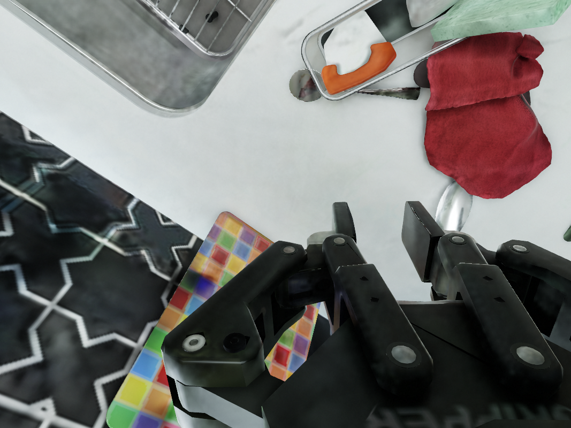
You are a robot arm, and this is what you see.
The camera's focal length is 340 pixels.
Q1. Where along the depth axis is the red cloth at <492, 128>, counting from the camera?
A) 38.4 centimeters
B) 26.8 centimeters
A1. A) 38.4 centimeters

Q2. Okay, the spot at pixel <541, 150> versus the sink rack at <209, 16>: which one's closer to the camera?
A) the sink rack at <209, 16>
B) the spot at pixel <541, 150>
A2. B) the spot at pixel <541, 150>

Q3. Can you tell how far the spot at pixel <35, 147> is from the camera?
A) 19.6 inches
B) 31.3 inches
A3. A) 19.6 inches

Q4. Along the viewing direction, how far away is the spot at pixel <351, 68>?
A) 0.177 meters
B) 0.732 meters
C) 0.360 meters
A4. C) 0.360 meters

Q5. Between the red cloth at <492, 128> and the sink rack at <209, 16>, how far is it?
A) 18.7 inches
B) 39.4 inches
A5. A) 18.7 inches

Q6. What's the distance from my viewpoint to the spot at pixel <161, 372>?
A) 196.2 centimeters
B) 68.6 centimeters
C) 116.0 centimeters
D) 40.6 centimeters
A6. D) 40.6 centimeters

